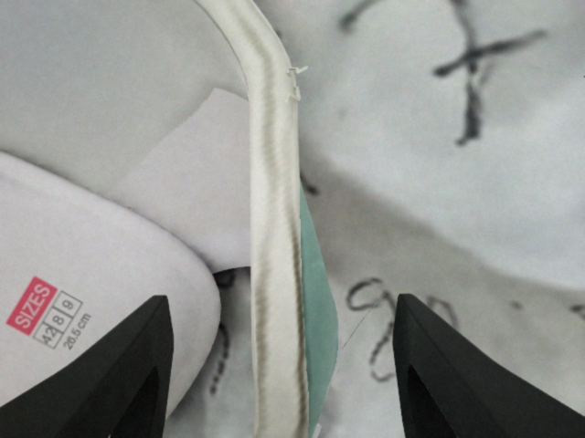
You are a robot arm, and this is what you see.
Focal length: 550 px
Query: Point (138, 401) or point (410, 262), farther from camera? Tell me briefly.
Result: My answer is point (410, 262).
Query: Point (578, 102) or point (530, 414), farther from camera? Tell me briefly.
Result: My answer is point (578, 102).
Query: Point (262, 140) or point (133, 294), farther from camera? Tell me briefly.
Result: My answer is point (133, 294).
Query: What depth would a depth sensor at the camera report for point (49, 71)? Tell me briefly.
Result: I'd estimate 156 millimeters.
